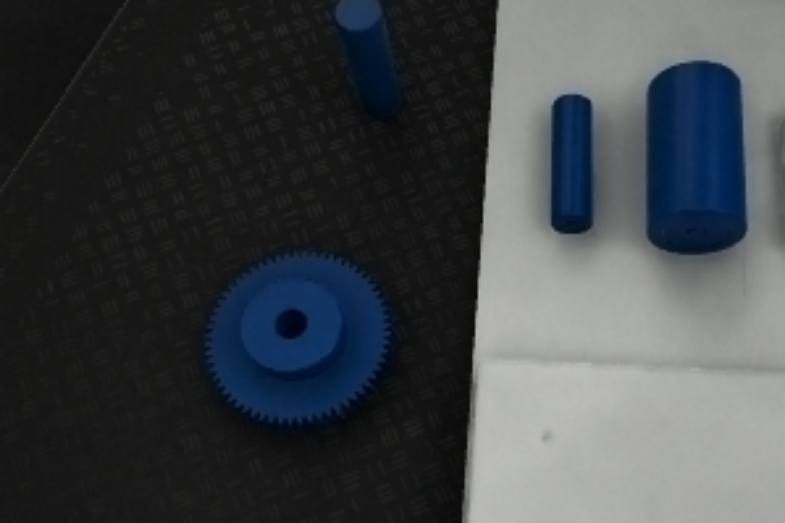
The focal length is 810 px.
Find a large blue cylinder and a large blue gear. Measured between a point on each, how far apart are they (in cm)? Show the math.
Large blue cylinder: pixel (715, 182), depth ≈ 26.1 cm
Large blue gear: pixel (292, 387), depth ≈ 26.8 cm
Gap in the image plane ≈ 15.3 cm
Depth gap = 26.8 − 26.1 = 0.7 cm
Total distance = √(gap in the image plane² + depth gap²) = √(15.3² + 0.7²) = 15.3 cm
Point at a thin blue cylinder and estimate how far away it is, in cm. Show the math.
Location: (573, 161)
Edge pixels: (572, 95), (572, 233)
Size in pixels = 233 − 95 = 138 px
Real size ≈ 5.1 cm
Depth = focal length × real size / size in pixels = 810 × 5.1 / 138 = 29.9 cm
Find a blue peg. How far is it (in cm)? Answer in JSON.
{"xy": [368, 48], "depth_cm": 27.7}
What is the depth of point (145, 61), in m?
0.323
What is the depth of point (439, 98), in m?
0.319
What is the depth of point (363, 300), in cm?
27.8
